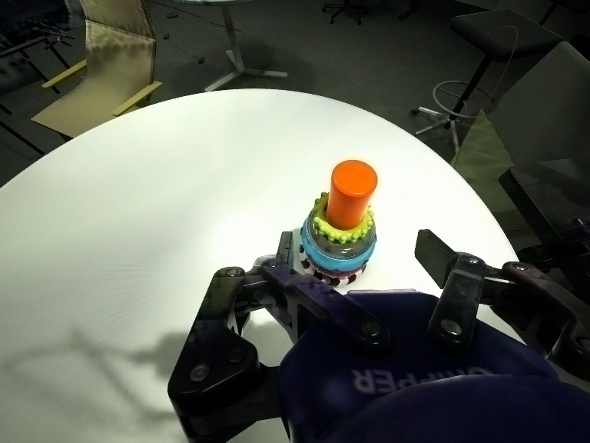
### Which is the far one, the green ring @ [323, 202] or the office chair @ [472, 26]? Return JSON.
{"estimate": "office chair"}

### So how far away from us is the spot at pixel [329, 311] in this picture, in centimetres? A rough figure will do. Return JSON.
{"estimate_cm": 8}

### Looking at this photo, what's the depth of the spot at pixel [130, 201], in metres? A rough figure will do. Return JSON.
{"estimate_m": 0.43}

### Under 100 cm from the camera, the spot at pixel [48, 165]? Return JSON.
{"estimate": true}

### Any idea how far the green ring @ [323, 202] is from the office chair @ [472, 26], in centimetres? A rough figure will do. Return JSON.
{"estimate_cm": 187}

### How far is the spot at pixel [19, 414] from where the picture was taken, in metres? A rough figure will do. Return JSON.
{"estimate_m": 0.30}

